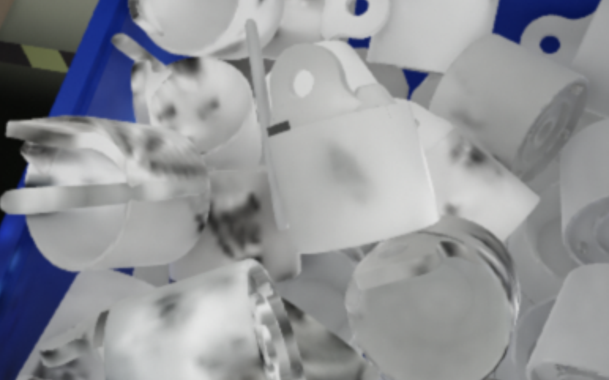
Determine whether the spot at pixel column 589, row 84 is positioned at a distance of less than 60 inches from the camera. (yes/no)
Answer: yes
Determine whether the spot at pixel column 601, row 60 is positioned at a distance of less than 30 inches from the camera. (yes/no)
Answer: yes
Determine whether the spot at pixel column 202, row 256 is positioned at a distance of less than 50 inches from the camera. (yes/no)
Answer: yes
Determine whether the spot at pixel column 190, row 43 is positioned at a distance of less than 30 inches from the camera. (yes/no)
Answer: yes
Determine whether the spot at pixel column 262, row 213 is positioned at a distance of less than 10 inches from the camera. (yes/no)
Answer: no
